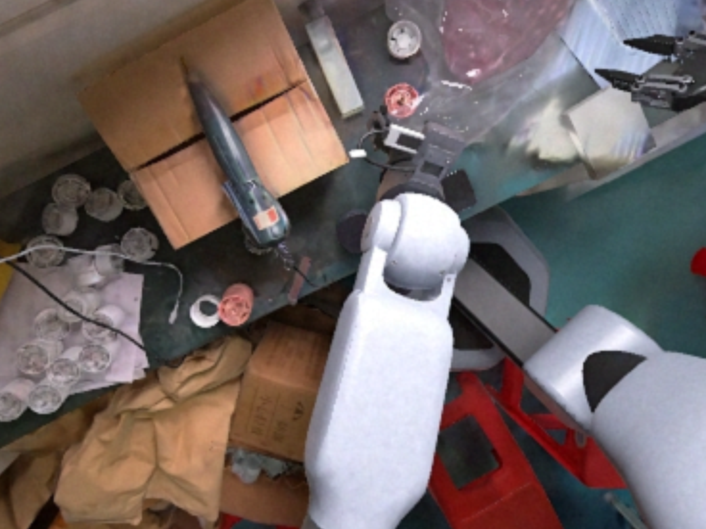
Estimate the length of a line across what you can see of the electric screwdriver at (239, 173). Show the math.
Real size ≈ 29.8 cm
Edges: (180, 55), (288, 269)
Size in pixels = √((288 − 180)² + (269 − 55)²) = 240 px
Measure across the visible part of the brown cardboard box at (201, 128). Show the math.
Real size ≈ 26.7 cm
Edges: (123, 168), (308, 74)
Size in pixels = √((308 − 123)² + (168 − 74)²) = 208 px
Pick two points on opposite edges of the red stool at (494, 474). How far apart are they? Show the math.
Real size ≈ 29.7 cm
Edges: (439, 507), (525, 456)
Size in pixels = √((525 − 439)² + (507 − 456)²) = 100 px
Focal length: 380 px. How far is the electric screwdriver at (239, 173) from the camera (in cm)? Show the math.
Distance = focal length × real size / size in pixels = 380 × 29.8 / 240 = 47.2 cm
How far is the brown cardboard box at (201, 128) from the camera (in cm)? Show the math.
Distance = focal length × real size / size in pixels = 380 × 26.7 / 208 = 48.8 cm
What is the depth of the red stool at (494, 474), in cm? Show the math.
Distance = focal length × real size / size in pixels = 380 × 29.7 / 100 = 112.9 cm
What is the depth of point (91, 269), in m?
0.654
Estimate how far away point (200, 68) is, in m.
0.477
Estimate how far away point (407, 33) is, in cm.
64.3
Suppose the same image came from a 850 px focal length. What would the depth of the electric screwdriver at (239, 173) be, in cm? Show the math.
Distance = focal length × real size / size in pixels = 850 × 29.8 / 240 = 105.5 cm
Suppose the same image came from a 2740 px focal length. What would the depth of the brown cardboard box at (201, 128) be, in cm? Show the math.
Distance = focal length × real size / size in pixels = 2740 × 26.7 / 208 = 351.7 cm
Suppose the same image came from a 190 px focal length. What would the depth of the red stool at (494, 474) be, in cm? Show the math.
Distance = focal length × real size / size in pixels = 190 × 29.7 / 100 = 56.4 cm
